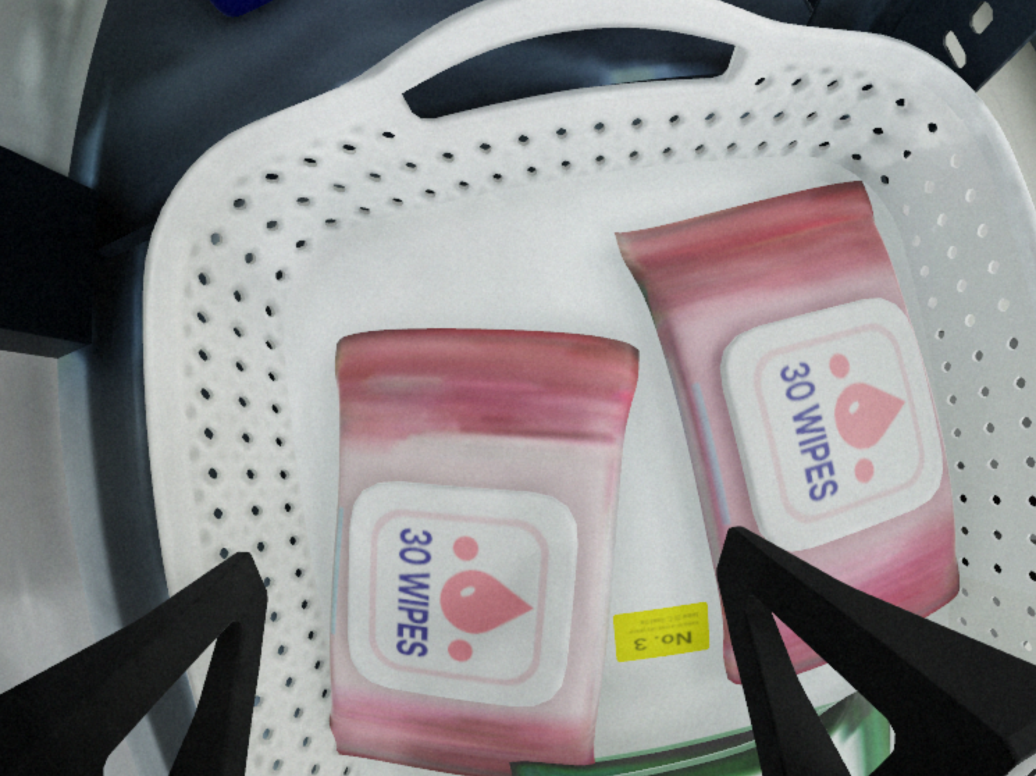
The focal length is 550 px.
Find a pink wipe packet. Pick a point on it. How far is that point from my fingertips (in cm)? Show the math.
Where the fingertips would meet: pixel (489, 568), depth ≈ 11.0 cm
Pink wipe packet: pixel (506, 607), depth ≈ 15.6 cm
Forward = object depth - fingertip depth = 15.6 - 11.0 = 4.6 cm
Right of the fingertips ≈ 0.5 cm
Down from the fingertips ≈ 2.3 cm
Total distance = √(forward² + right² + down²) = √(4.6² + 0.5² + 2.3²) = 5.2 cm
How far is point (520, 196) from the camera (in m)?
0.184
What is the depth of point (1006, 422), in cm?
12.1
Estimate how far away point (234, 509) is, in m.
0.158
